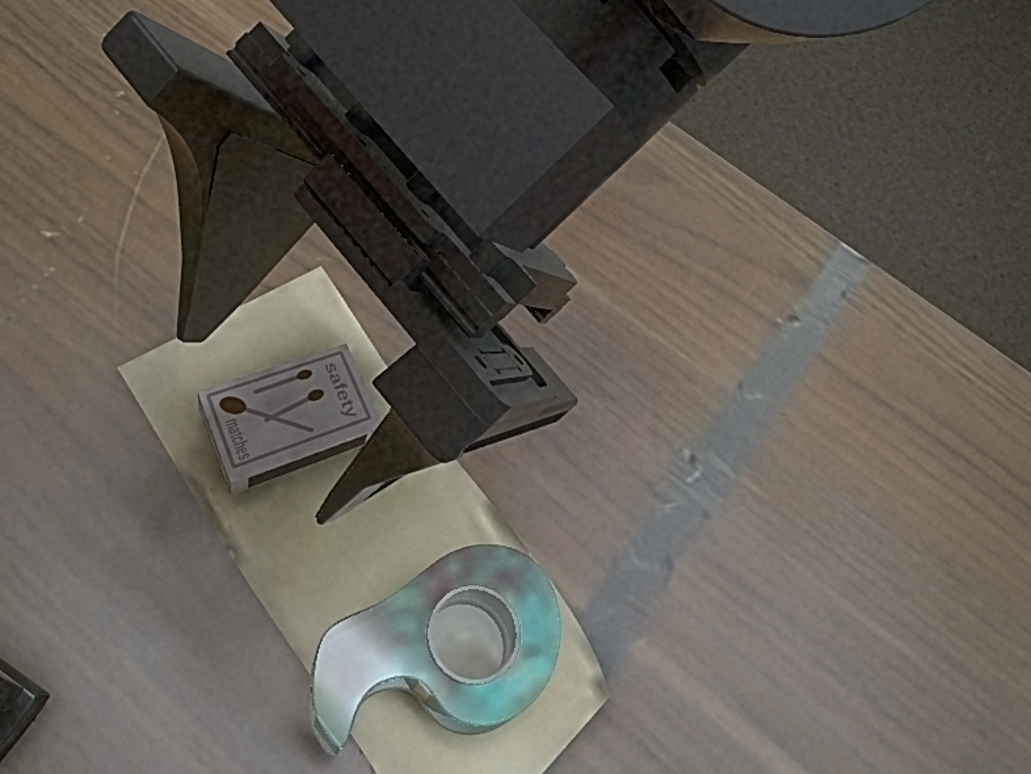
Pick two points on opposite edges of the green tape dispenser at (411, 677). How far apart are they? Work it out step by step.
Real span ≈ 8.3 cm
Edge pixels: (316, 737), (554, 590)
Span in the image = √((554 − 316)² + (737 − 590)²) = 280 px
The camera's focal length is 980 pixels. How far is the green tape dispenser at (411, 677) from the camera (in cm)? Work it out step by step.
Distance from the camera = focal length × real span / span in the image = 980 × 8.3 / 280 = 29.1 cm
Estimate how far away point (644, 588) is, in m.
0.345
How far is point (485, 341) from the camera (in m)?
0.214
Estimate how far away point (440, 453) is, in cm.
18.0
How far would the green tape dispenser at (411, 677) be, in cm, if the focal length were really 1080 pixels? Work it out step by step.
Distance from the camera = focal length × real span / span in the image = 1080 × 8.3 / 280 = 32.0 cm
